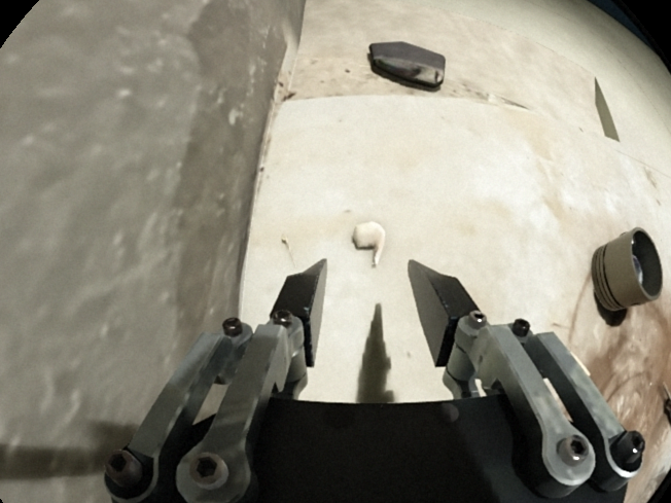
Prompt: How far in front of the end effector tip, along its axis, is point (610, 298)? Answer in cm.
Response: 1.2 centimetres

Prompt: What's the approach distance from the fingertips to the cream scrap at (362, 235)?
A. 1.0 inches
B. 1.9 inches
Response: B

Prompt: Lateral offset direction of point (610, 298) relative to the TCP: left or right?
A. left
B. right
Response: B

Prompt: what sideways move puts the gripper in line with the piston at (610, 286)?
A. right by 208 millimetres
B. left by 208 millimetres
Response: A

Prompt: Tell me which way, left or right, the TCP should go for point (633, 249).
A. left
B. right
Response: B

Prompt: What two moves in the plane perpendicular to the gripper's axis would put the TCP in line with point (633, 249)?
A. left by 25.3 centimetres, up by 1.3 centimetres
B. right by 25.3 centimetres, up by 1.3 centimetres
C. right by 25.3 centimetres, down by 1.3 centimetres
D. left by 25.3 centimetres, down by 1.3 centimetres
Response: B

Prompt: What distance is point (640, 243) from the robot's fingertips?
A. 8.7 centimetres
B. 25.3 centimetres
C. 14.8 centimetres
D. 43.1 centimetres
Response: B

